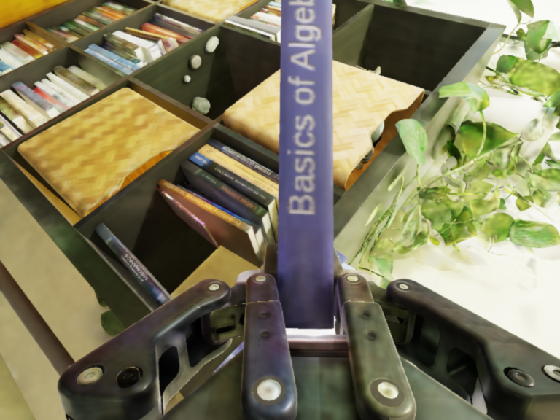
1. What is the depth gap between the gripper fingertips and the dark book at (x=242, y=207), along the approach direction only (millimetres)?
394
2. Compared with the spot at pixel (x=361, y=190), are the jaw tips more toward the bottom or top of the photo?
bottom
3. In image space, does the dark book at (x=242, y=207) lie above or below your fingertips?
above
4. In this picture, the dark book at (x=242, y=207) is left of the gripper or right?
left
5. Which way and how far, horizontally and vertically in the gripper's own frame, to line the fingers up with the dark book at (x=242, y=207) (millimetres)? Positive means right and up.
(-83, -84)
